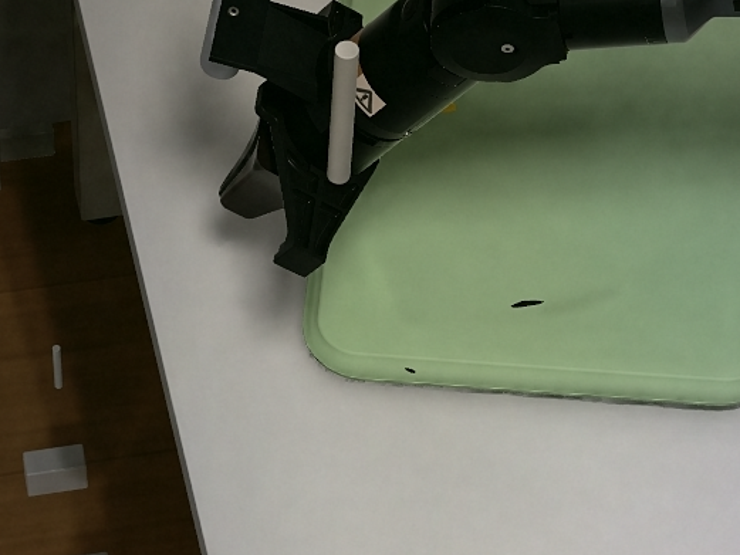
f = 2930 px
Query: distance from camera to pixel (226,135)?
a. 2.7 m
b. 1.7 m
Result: b. 1.7 m
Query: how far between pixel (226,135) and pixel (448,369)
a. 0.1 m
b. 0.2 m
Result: b. 0.2 m
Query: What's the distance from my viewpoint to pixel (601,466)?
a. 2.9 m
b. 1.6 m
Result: b. 1.6 m
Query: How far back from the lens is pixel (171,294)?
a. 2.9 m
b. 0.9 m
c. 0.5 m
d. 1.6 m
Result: d. 1.6 m
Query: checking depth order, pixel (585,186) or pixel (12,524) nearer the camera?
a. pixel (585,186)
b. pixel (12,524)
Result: a. pixel (585,186)
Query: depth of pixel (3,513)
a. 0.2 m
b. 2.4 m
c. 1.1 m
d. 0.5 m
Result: b. 2.4 m
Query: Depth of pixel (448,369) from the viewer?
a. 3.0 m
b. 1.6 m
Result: b. 1.6 m
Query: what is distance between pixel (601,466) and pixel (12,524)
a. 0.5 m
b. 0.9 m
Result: b. 0.9 m
